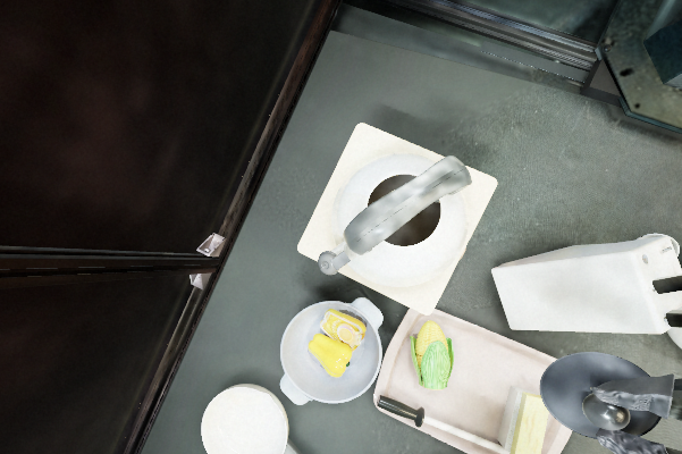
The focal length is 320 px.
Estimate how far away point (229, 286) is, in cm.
46.2
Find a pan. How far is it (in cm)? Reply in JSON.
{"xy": [232, 443], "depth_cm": 44.7}
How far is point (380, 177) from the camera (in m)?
0.253
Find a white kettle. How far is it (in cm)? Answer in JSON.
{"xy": [402, 211], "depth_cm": 20.0}
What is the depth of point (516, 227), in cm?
40.4
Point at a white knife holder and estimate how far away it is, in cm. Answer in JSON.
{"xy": [554, 293], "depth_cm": 32.5}
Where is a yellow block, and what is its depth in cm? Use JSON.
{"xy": [535, 415], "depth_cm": 36.0}
